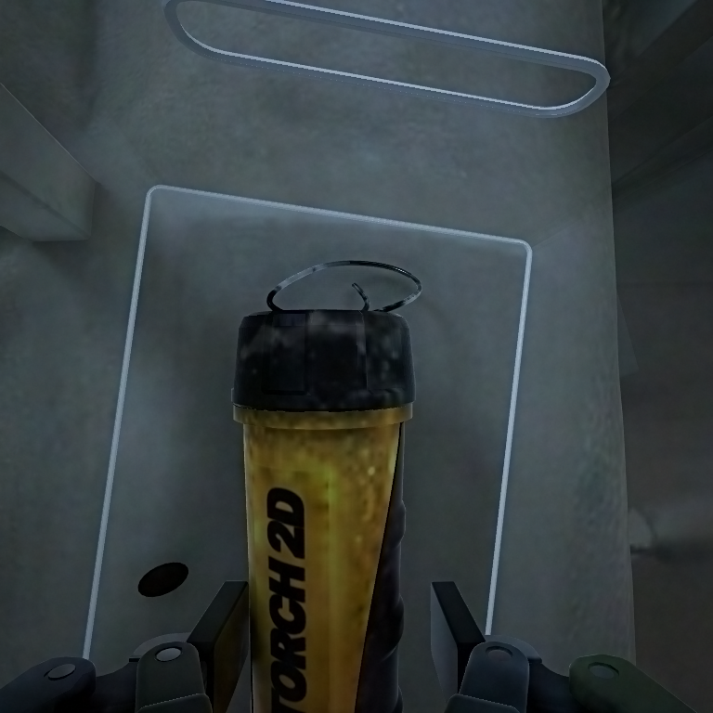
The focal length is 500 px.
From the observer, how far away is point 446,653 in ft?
0.40

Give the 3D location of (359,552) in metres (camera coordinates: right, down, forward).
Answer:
(0.001, 0.049, 0.125)

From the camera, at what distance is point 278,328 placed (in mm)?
123

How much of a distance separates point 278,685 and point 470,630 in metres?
0.05

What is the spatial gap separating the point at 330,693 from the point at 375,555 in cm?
3.5

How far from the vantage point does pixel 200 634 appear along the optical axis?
0.12 meters

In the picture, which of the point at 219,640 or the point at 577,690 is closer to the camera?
the point at 577,690

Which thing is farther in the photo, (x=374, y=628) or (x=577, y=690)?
(x=374, y=628)

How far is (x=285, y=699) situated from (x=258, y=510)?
0.05 metres

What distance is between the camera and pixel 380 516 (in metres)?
0.13

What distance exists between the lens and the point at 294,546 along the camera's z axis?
12.3 cm

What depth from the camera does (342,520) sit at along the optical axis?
4.82 inches

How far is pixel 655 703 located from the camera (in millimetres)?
87

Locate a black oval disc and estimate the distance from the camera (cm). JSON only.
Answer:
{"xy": [155, 579], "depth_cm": 16.9}

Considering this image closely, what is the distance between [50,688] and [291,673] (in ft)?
0.18

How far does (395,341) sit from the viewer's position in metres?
0.13

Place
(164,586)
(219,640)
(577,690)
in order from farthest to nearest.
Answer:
(164,586) > (219,640) > (577,690)

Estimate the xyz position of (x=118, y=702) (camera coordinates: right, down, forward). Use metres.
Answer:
(-0.046, 0.067, 0.096)
